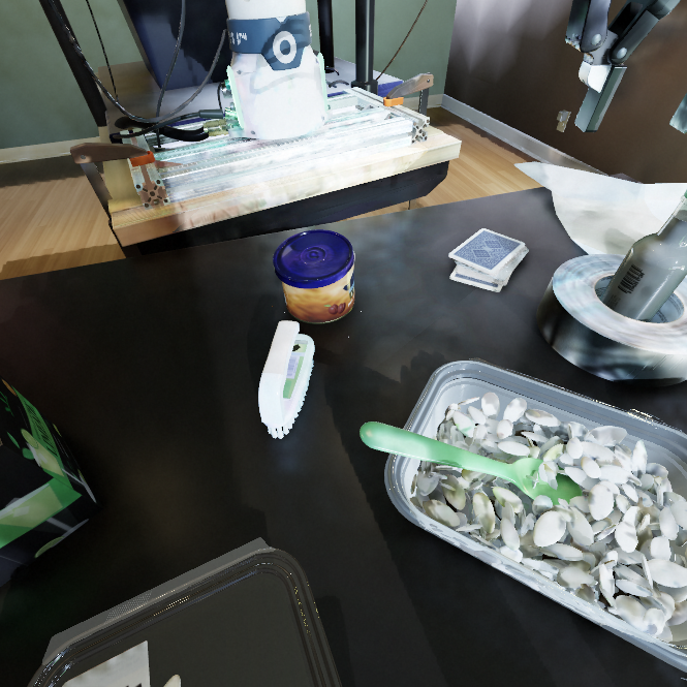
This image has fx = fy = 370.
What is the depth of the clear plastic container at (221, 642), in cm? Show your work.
Actual size ≈ 17.4 cm
Opposite edges: (49, 642), (327, 642)
Size in the image = 327 - 49 = 278 px
Depth = focal length * actual size / size in the image = 370 * 17.4 / 278 = 23.2 cm
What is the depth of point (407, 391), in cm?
35.5
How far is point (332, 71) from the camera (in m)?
0.961
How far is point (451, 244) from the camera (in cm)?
52.5
